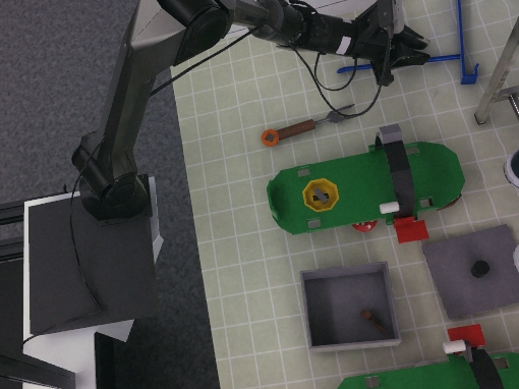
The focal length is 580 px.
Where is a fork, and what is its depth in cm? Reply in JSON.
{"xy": [302, 125], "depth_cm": 96.1}
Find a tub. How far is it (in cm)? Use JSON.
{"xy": [336, 321], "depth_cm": 85.3}
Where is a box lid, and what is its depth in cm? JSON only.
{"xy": [480, 273], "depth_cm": 80.7}
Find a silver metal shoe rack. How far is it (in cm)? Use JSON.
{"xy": [511, 52], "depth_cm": 73.0}
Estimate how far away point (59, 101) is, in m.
2.054
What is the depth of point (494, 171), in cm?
88.2
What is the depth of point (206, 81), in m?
1.054
